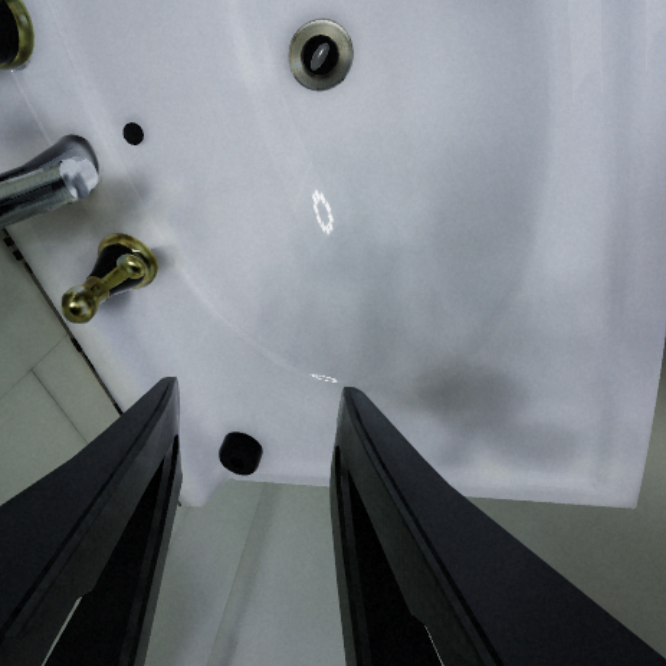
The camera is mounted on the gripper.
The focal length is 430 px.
<question>Depth reading at the sink drain stopper located at (320, 43)?</question>
<answer>It's 37.7 centimeters away.</answer>
<question>Depth reading at the short black cylinder located at (242, 449)?</question>
<answer>It's 52.5 centimeters away.</answer>
<question>Depth reading at the spot at pixel (553, 463)?</question>
<answer>It's 47.4 centimeters away.</answer>
<question>Depth reading at the spot at pixel (453, 148)?</question>
<answer>It's 37.8 centimeters away.</answer>
